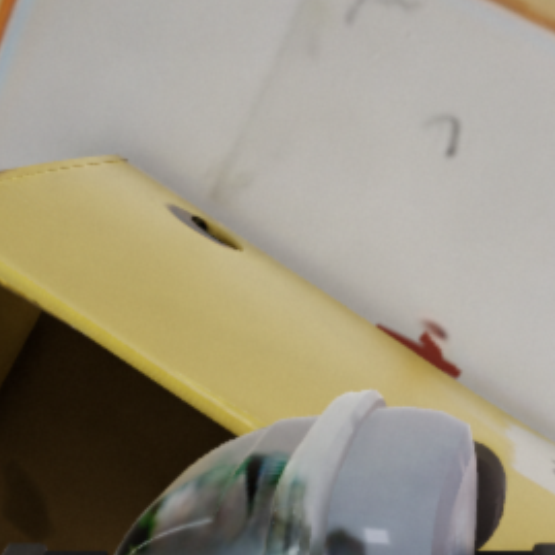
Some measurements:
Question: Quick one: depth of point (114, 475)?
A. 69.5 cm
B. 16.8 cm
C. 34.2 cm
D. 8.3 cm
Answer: C. 34.2 cm

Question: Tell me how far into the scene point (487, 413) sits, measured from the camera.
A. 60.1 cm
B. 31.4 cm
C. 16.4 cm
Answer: B. 31.4 cm

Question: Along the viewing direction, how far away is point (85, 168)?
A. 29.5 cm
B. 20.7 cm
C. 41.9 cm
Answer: A. 29.5 cm

